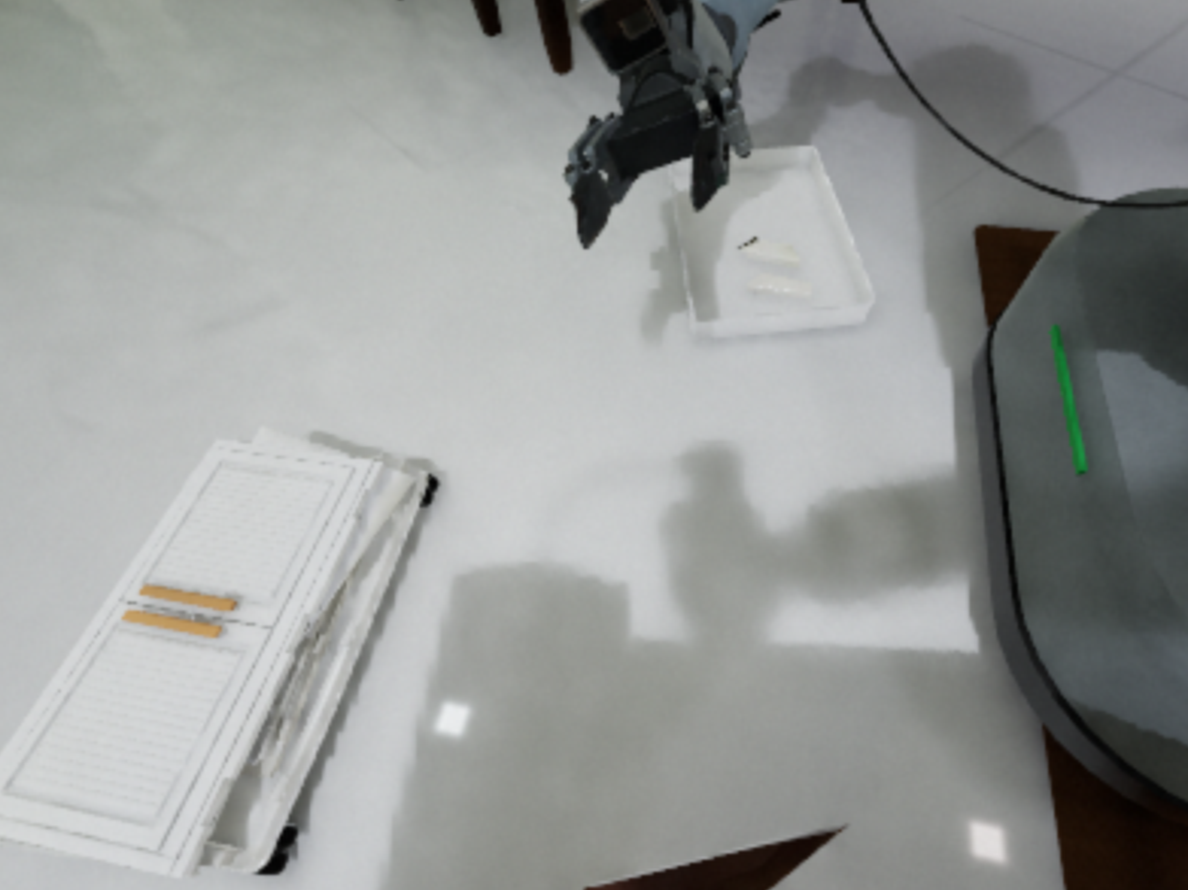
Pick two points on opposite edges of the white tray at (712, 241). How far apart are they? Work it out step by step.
True span: about 27.4 cm
Edge pixels: (677, 254), (849, 230)
Span in the image = sqrt((849 - 677)^2 + (254 - 230)^2) = 174 px
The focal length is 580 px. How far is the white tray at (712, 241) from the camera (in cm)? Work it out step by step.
Depth = focal length * true span / span in the image = 580 * 27.4 / 174 = 91.3 cm
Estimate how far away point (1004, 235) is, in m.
0.945
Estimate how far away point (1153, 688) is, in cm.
39.4
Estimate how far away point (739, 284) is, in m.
0.906
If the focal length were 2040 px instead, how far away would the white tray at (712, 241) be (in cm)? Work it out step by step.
Depth = focal length * true span / span in the image = 2040 * 27.4 / 174 = 321.2 cm
